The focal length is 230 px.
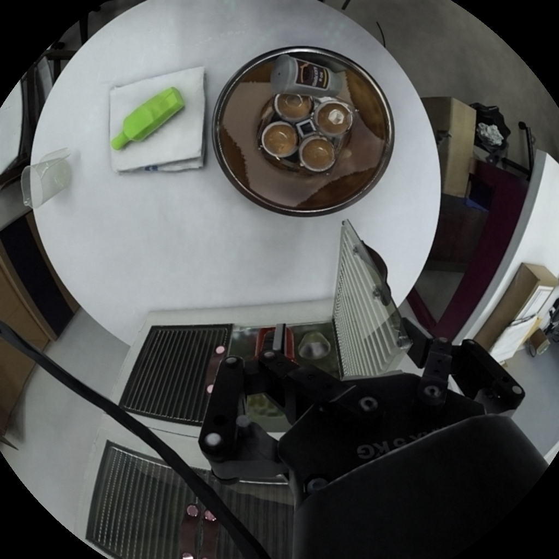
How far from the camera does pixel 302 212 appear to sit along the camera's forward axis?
0.254m

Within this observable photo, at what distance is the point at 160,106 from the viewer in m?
0.194

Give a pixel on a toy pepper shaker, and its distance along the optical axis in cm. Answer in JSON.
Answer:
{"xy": [304, 75], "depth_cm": 14.7}

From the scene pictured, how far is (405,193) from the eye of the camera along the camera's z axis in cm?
30.2

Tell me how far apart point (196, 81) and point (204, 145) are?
9.4 cm

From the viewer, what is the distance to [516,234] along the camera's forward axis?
0.329m

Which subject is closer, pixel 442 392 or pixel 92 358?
pixel 442 392

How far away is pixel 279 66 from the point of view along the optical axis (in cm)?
14.9

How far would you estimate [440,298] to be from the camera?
970mm

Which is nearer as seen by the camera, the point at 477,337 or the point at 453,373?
the point at 453,373

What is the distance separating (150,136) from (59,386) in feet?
3.144

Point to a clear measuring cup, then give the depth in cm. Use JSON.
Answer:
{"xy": [48, 172], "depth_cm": 20.4}

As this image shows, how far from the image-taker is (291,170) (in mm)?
285

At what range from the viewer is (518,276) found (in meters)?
0.361

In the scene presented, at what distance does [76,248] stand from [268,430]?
2.121 feet

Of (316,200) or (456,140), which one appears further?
(456,140)

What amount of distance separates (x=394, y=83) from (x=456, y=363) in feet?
1.115

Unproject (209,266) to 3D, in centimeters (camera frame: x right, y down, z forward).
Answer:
(-12.7, -2.4, 39.6)

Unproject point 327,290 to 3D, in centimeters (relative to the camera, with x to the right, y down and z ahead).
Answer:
(9.3, 2.1, 42.6)
